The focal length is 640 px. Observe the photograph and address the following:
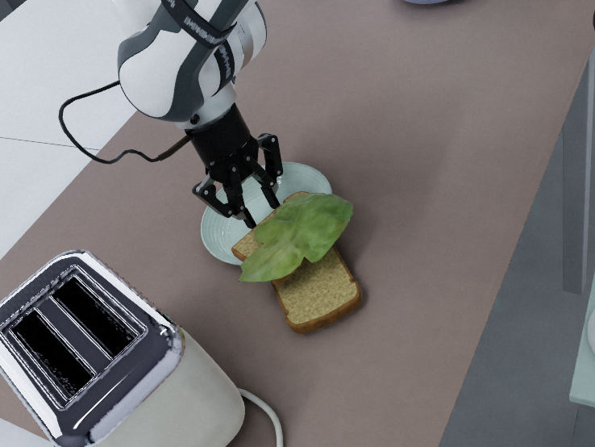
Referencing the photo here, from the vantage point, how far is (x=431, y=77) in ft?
3.513

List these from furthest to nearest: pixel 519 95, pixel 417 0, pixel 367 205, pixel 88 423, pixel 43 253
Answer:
pixel 417 0 > pixel 43 253 > pixel 519 95 > pixel 367 205 > pixel 88 423

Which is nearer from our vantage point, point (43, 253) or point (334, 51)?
point (43, 253)

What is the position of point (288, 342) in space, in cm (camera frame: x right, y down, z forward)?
(-1.1, 14.7, 79.5)

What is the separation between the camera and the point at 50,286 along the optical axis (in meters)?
0.714

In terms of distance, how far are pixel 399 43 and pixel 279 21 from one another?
30.7cm

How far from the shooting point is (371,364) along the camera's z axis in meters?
0.740

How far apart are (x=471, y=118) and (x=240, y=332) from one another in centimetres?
47.4

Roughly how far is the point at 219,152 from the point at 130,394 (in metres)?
0.342

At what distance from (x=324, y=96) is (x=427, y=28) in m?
0.238

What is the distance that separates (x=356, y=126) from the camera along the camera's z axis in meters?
1.042

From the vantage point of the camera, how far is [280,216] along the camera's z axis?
34.24 inches

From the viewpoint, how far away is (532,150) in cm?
89.3

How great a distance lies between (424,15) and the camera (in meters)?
1.206

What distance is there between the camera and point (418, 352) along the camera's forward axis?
73.3 cm

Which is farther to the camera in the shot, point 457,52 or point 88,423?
point 457,52

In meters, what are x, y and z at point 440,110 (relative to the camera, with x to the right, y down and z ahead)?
(0.225, -0.178, 1.008)
